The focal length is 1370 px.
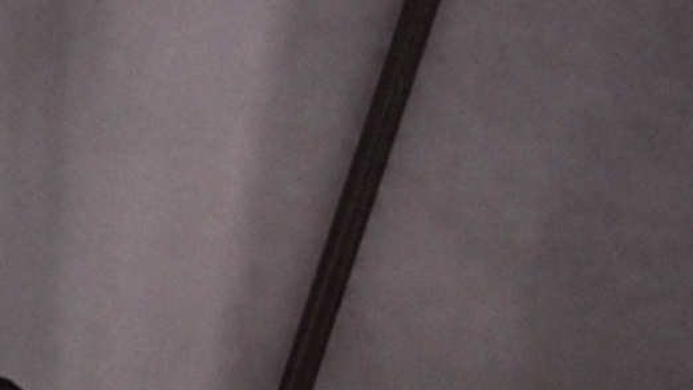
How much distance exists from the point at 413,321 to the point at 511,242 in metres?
0.02

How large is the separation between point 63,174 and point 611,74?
76 millimetres

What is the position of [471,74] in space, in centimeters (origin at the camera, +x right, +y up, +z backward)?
(1.7, 1.6, -18.6)

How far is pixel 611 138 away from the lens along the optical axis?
190mm

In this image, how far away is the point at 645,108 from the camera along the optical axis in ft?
0.62

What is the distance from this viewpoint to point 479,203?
193 millimetres

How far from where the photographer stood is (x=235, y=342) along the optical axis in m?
0.20

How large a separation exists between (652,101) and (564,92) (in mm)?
12

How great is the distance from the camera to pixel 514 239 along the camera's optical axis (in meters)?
0.20

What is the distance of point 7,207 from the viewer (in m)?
0.19

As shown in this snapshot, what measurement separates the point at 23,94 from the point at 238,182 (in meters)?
0.03

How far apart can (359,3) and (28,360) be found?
0.07 metres

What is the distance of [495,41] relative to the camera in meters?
0.18

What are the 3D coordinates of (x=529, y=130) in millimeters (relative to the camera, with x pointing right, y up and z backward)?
(25, 9, -189)

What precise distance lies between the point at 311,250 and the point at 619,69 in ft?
0.16

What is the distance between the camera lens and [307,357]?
0.20 m

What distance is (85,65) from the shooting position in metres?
0.18

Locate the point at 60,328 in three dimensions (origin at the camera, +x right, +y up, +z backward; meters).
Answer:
(-0.041, -0.019, -0.196)
